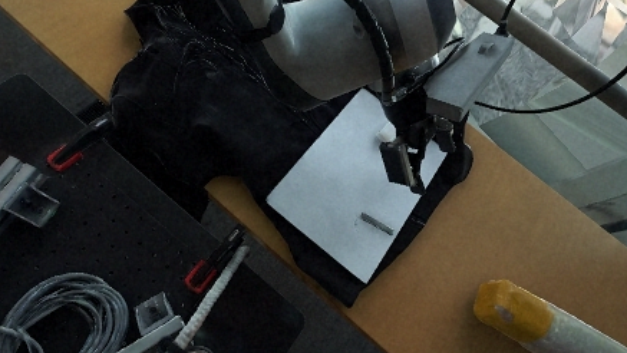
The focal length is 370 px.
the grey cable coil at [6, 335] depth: 42 cm
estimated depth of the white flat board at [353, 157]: 64 cm
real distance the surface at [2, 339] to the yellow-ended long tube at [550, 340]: 71 cm
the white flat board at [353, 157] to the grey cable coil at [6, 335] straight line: 53 cm
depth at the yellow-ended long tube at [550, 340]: 55 cm
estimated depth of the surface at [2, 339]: 42 cm
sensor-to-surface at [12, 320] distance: 43 cm
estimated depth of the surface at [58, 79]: 132 cm
